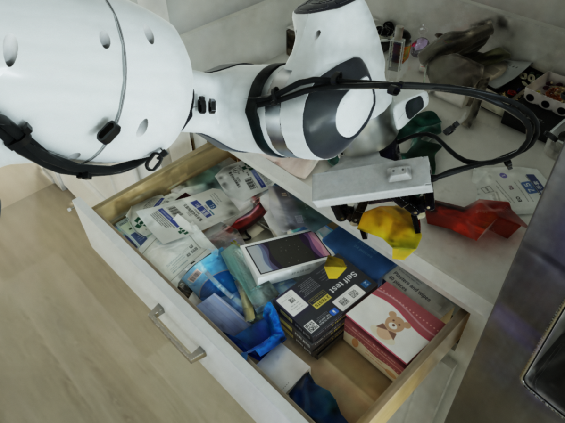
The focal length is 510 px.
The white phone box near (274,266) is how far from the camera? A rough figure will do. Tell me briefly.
Roughly 101 cm.
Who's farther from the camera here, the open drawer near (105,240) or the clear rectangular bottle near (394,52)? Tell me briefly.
The clear rectangular bottle is further.
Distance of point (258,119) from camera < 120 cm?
yes
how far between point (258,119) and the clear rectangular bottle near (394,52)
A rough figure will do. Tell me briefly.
Roughly 89 cm.
